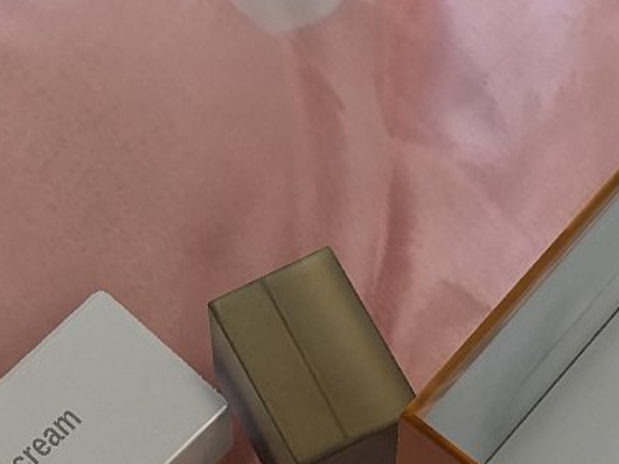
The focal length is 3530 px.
From the look of it, the gold small box @ [319, 365] is 39.3 inches from the camera.
Seen from the camera, point [479, 359] lies at a depth of 37.2 inches.
The z-distance from the camera to the white long carton @ [85, 397] is 40.1 inches.
